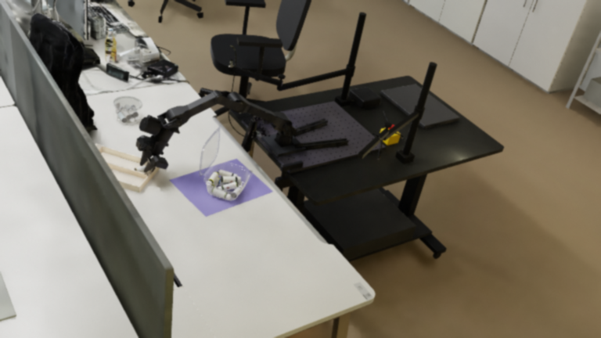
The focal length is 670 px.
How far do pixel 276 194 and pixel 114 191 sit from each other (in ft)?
2.874

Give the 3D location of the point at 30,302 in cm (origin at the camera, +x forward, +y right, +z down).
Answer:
(206.2, -82.9, 41.0)

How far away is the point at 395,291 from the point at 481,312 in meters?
0.442

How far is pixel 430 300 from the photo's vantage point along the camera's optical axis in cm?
338.8

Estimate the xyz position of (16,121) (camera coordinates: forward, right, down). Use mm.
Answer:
(2820, -1196, -199)

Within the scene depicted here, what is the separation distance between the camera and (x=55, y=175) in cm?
256.4

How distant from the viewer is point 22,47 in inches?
102.39

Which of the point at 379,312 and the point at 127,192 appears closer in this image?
the point at 127,192

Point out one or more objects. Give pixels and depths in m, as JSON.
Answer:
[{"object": "clear plastic box", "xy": [206, 161], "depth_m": 2.618}, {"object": "purple mat", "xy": [197, 195], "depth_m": 2.612}]

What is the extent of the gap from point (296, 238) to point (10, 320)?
1.007 metres

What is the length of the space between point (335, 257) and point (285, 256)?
0.611 feet

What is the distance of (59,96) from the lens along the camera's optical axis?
7.482 feet

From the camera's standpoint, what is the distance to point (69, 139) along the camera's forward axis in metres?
2.275

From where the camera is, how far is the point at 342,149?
117.84 inches

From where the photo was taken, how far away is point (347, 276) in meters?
2.383

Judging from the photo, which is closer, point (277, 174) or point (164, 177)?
point (164, 177)

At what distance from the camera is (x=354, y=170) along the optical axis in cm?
290.3

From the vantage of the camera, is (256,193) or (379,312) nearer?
(256,193)
